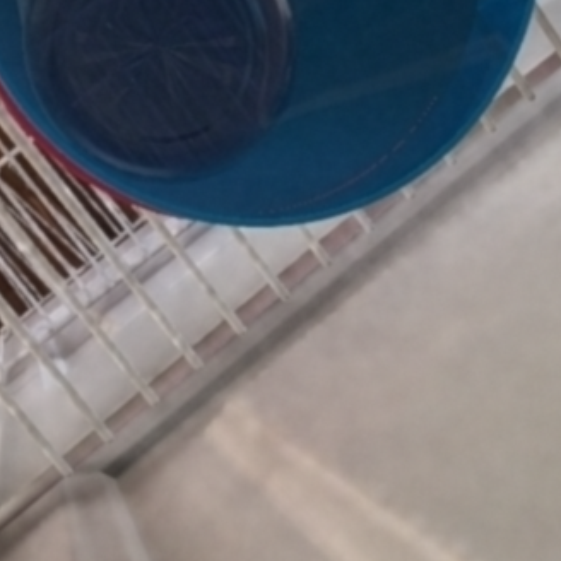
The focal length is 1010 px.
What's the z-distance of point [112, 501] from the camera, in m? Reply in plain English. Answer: The depth is 0.224m.
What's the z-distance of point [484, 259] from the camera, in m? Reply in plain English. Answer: The depth is 0.193m.
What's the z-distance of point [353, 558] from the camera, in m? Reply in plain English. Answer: The depth is 0.133m.
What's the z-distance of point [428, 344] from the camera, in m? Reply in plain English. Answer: The depth is 0.172m.
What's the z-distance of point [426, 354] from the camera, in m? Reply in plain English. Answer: The depth is 0.169m.
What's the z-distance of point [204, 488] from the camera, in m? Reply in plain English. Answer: The depth is 0.202m.
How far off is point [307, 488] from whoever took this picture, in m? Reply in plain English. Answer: 0.159m.
